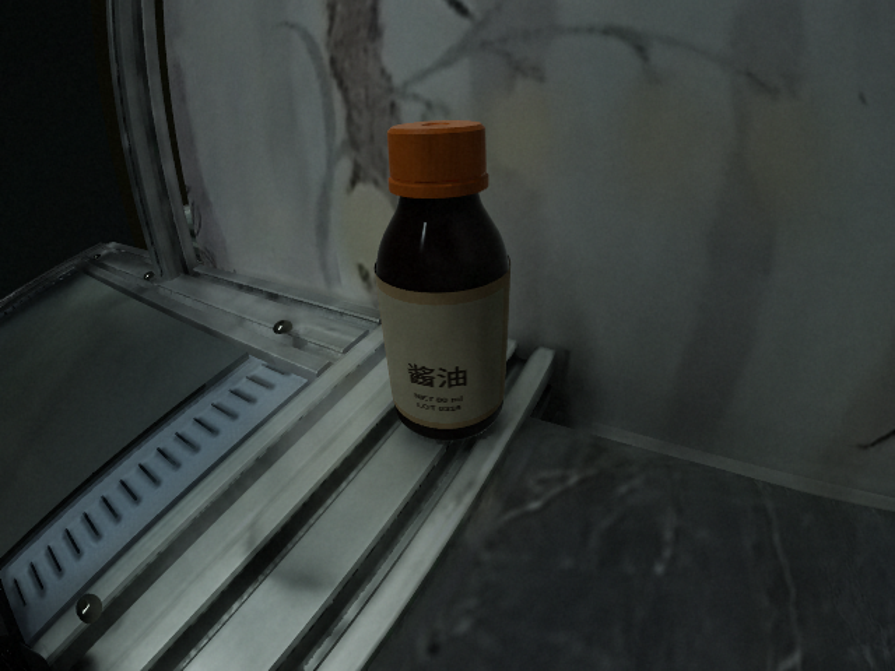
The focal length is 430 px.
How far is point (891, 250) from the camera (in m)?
0.095
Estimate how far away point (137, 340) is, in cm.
20.6
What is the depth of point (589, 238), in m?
0.161
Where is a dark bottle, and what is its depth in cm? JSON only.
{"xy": [466, 322], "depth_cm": 11.9}
